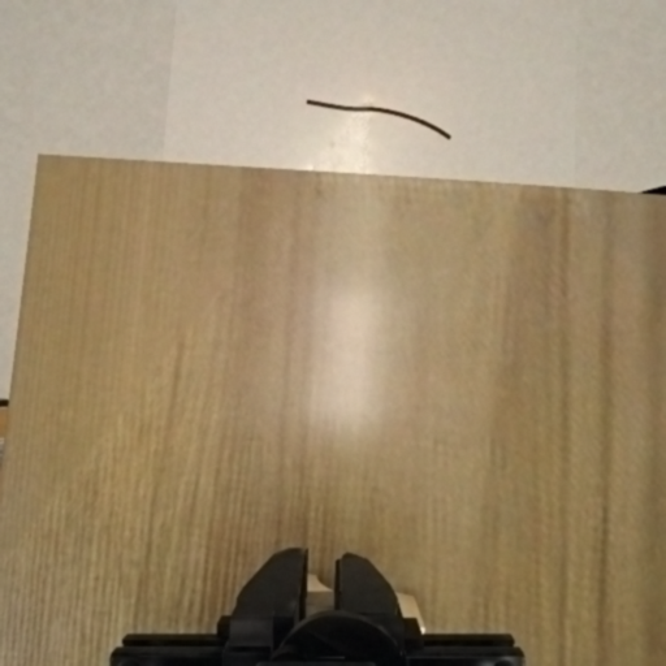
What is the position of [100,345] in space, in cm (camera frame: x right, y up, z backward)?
(-12.0, -0.6, -25.0)

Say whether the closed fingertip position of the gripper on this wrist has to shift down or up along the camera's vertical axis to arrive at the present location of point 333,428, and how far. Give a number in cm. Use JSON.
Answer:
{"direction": "up", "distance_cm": 3.7}

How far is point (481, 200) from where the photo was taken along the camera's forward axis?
0.840 ft

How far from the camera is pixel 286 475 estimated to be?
24.5cm

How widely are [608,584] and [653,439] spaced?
7.6 cm

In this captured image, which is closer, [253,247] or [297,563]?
[297,563]

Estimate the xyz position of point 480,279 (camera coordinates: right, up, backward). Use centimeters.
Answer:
(7.7, 2.8, -25.3)

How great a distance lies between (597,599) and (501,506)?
0.06m

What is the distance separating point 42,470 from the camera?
245 millimetres

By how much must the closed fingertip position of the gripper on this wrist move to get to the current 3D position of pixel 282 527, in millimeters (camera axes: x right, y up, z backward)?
(-21, -12, -79)

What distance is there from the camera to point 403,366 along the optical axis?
0.25 meters

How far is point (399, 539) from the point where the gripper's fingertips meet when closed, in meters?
0.09

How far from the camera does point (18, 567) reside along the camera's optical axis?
0.24 meters

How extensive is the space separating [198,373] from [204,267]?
0.183 ft

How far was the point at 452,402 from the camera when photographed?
0.812 feet

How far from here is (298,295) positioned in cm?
25.2

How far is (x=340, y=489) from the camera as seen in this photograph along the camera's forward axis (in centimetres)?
24.4

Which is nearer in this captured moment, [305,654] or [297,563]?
[305,654]

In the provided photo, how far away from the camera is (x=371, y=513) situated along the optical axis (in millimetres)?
243

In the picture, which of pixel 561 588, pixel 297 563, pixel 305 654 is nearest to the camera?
pixel 305 654

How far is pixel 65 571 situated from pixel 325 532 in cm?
13.1

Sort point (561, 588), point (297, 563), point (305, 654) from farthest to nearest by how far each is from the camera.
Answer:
1. point (561, 588)
2. point (297, 563)
3. point (305, 654)

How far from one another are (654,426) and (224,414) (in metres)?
0.22

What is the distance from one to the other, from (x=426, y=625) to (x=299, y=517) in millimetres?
81

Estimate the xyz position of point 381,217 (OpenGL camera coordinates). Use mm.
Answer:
(26, 61, -256)

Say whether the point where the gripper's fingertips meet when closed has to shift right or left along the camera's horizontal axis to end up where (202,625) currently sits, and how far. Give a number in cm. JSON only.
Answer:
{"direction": "left", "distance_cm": 6.1}

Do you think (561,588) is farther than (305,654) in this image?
Yes
